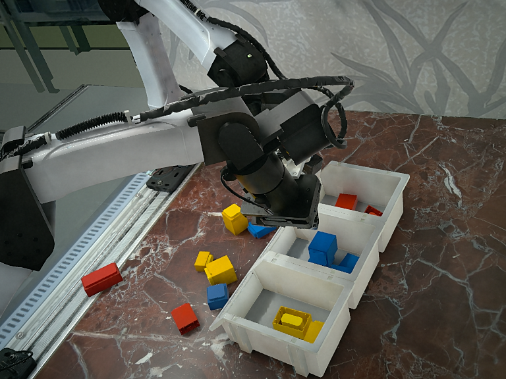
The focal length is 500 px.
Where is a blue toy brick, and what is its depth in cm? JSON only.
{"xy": [325, 243], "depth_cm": 78.2}
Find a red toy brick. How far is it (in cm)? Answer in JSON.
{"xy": [180, 318], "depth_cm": 76.9}
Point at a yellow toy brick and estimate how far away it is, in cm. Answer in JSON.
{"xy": [224, 267], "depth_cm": 81.0}
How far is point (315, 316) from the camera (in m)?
0.74
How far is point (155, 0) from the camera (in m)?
0.81
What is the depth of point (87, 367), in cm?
75.1
